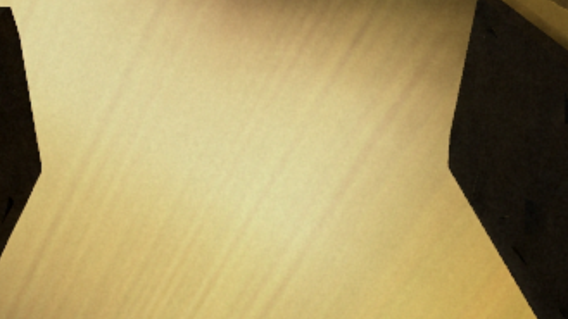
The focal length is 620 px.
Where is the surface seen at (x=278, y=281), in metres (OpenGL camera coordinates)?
(-0.002, -0.038, -0.197)

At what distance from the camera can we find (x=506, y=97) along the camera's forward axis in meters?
0.069

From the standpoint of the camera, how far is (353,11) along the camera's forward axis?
0.549ft

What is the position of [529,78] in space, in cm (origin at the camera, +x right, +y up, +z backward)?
(2.4, 0.8, -6.3)

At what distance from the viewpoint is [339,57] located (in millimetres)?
172

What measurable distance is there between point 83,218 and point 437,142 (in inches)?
4.26

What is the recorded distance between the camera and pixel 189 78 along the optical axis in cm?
17.3

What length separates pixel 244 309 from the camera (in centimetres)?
20.0

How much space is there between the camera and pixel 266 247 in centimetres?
19.2

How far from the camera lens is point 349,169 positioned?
0.184 meters

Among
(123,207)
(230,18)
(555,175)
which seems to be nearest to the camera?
(555,175)

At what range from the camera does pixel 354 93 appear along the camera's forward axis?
0.576ft

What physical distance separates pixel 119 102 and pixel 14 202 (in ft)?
0.358

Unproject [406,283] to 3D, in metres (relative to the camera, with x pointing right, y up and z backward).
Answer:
(0.037, -0.038, -0.197)

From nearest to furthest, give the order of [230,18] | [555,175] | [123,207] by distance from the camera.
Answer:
[555,175], [230,18], [123,207]

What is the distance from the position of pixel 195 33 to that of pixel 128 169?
46mm

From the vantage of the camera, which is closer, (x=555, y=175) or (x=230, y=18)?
(x=555, y=175)

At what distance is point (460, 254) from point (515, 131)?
134 millimetres

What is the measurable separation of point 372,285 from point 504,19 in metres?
0.139

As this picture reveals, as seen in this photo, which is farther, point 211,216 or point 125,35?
point 211,216

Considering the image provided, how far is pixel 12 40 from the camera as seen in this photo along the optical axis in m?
0.071

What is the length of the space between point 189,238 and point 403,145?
0.230 ft
